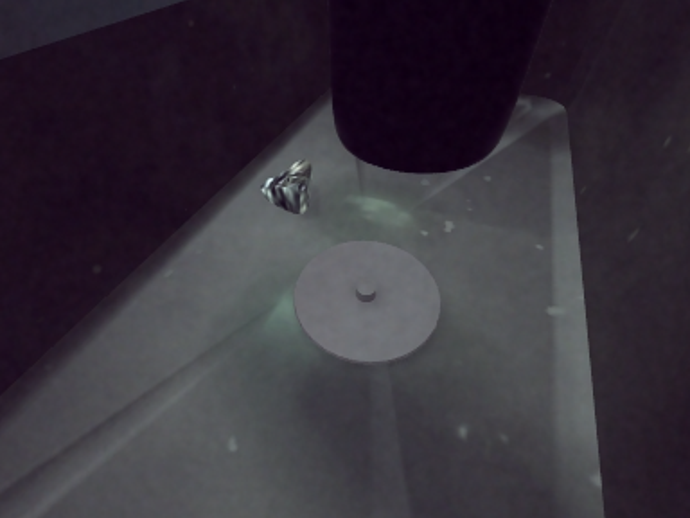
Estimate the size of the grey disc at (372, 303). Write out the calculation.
Real span ≈ 10.7 cm
Edges: (293, 303), (440, 303)
Span in the image = 440 - 293 = 147 px
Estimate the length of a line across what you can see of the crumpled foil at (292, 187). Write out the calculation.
Real span ≈ 4.2 cm
Edges: (283, 172), (306, 210)
Span in the image = √((306 - 283)² + (210 - 172)²) = 44 px
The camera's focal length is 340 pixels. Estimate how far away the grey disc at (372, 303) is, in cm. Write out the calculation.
Depth = focal length × real span / span in the image = 340 × 10.7 / 147 = 24.7 cm
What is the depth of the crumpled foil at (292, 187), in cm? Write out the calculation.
Depth = focal length × real span / span in the image = 340 × 4.2 / 44 = 32.5 cm
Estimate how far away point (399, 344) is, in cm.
22.6
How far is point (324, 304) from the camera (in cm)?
25.3
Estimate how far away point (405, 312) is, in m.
0.245
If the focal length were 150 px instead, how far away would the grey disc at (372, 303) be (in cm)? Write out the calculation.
Depth = focal length × real span / span in the image = 150 × 10.7 / 147 = 10.9 cm
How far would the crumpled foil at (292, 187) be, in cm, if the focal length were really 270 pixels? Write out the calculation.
Depth = focal length × real span / span in the image = 270 × 4.2 / 44 = 25.8 cm
